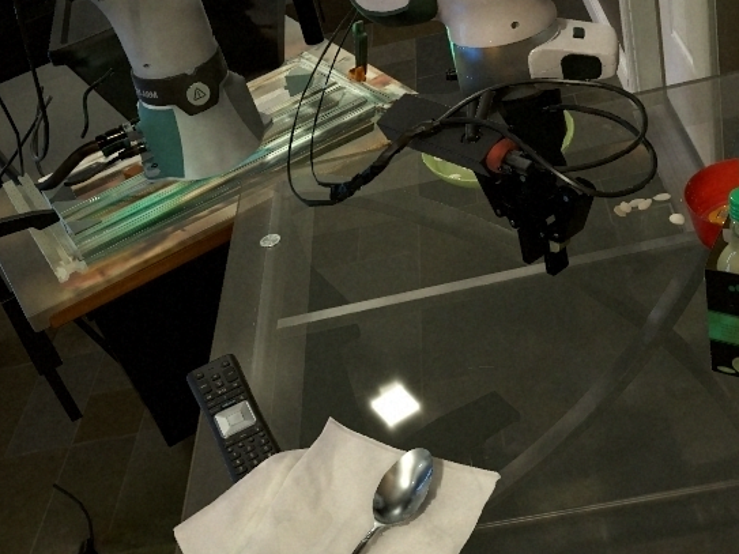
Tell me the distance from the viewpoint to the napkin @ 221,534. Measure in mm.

about 819 millimetres

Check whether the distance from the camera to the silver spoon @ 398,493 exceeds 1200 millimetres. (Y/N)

N

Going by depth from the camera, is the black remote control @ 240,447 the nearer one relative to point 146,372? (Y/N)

Y

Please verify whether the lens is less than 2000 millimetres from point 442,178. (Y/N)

Y

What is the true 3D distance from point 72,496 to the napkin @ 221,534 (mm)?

about 1319 millimetres

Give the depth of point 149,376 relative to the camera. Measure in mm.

about 1985 millimetres

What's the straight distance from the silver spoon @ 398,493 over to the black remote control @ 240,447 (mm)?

about 152 millimetres

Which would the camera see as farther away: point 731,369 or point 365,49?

point 365,49

